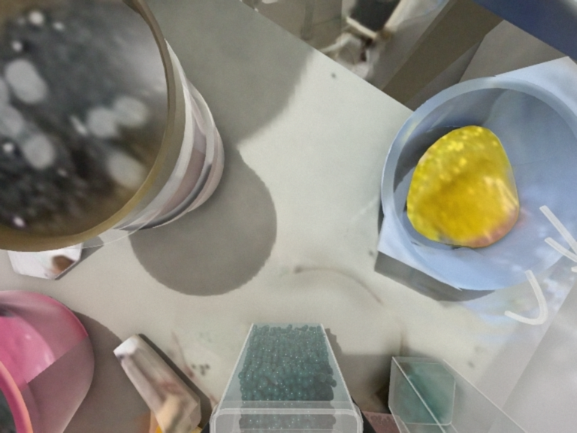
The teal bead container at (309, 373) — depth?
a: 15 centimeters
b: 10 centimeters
b: 10 centimeters

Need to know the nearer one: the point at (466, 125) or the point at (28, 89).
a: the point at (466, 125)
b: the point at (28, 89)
b: the point at (28, 89)

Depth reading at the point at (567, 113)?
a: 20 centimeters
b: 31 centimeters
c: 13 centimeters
c: 13 centimeters

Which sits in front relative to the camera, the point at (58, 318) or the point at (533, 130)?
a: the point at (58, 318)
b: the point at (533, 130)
b: the point at (533, 130)

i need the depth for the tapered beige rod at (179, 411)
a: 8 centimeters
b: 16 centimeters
b: 16 centimeters

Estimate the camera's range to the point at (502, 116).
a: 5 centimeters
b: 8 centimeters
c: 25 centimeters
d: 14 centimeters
d: 14 centimeters

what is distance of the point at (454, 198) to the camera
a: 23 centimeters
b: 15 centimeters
b: 15 centimeters

